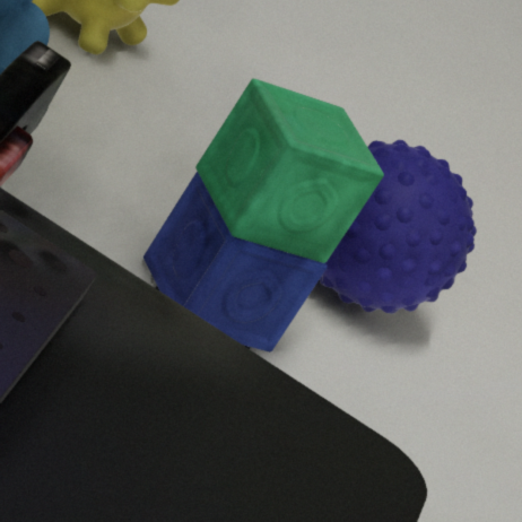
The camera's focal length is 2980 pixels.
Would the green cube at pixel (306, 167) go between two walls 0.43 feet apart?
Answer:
Yes
